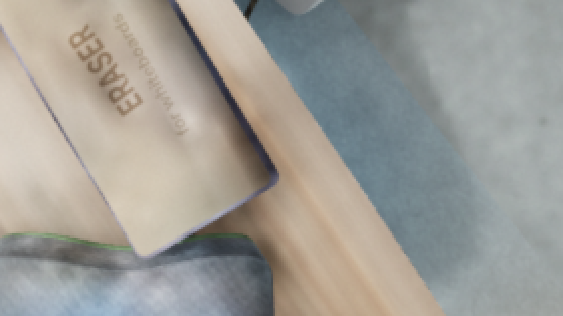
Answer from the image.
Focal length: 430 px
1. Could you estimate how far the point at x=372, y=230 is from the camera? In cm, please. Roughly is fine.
Approximately 21 centimetres.
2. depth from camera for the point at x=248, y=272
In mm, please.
Approximately 159 millimetres.
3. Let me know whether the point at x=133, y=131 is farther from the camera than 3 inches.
Yes.
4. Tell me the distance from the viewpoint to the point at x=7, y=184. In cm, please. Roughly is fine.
Approximately 16 centimetres.
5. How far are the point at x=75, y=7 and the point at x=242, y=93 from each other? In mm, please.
Approximately 80 millimetres.
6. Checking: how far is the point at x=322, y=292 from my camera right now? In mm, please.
Approximately 202 millimetres.
